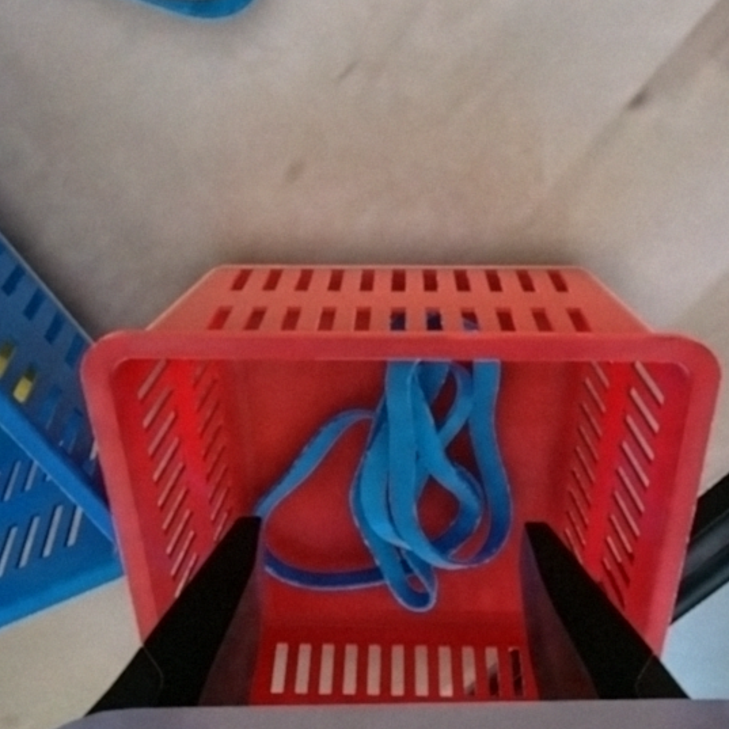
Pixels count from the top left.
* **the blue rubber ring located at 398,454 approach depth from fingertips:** 2 inches
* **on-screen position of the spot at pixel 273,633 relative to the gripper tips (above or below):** below
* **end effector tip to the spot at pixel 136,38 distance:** 5 inches
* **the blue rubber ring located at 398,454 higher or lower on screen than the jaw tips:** higher
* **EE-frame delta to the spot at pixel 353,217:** 0 inches to the left, 1 inch up, 3 inches forward
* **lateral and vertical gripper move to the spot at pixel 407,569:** 0 inches to the right, 3 inches down
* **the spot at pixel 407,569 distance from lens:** 10 inches
